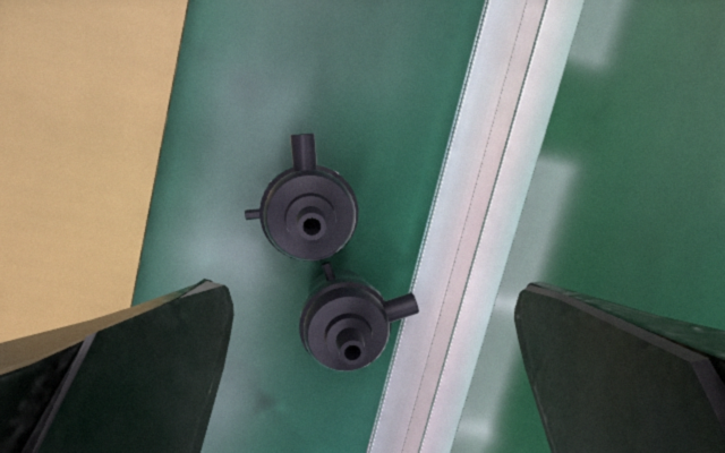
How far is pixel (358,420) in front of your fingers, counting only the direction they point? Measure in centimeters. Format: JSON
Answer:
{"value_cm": 3.2}
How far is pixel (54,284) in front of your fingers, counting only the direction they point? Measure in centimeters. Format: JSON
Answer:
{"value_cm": 5.3}
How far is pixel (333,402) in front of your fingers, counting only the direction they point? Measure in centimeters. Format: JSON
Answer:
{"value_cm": 3.6}
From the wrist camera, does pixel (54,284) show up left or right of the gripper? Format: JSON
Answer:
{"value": "left"}
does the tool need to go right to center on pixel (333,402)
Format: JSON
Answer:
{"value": false}
